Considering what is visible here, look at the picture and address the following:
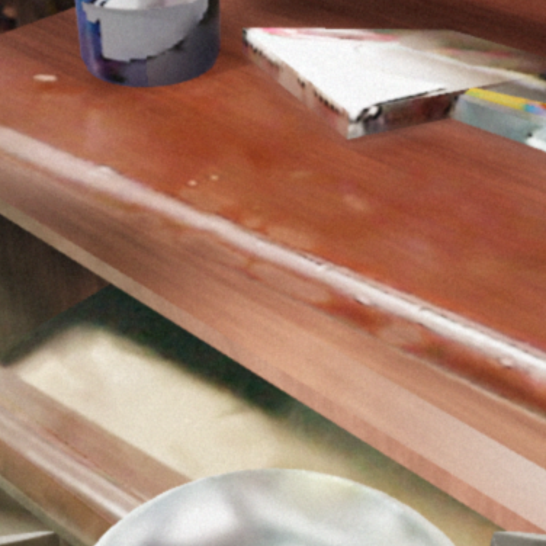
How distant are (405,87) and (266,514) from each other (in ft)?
1.246

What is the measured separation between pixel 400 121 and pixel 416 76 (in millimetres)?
30

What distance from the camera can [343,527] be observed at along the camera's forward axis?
11.9 cm

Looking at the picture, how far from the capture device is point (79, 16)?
508 millimetres

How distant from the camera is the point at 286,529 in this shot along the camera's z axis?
0.121m

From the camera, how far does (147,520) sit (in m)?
0.118

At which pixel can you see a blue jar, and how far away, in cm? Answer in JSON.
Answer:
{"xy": [164, 18], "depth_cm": 49.1}

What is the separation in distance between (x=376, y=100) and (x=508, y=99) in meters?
0.060

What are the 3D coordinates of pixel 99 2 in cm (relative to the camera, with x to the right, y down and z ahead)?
(-8.2, -12.7, 48.6)

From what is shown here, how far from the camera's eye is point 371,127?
1.534 feet

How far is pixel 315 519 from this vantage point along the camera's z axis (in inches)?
4.75

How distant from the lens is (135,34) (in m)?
0.493

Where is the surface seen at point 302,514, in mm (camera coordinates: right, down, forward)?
(4, 29, 121)

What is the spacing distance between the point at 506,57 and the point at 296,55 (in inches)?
4.00

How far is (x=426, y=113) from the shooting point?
47.6 centimetres
